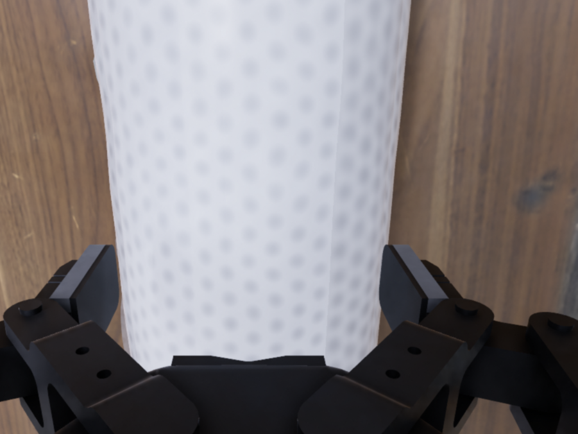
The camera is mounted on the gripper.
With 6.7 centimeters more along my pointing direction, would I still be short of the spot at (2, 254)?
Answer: yes
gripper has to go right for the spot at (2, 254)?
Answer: no
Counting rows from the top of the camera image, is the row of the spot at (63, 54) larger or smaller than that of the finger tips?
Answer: smaller
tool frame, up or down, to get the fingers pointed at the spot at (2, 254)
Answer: down
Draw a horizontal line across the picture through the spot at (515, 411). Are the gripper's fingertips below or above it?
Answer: above
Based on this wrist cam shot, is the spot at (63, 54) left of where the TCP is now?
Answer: yes
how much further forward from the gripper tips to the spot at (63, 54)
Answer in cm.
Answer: about 15.0 centimeters
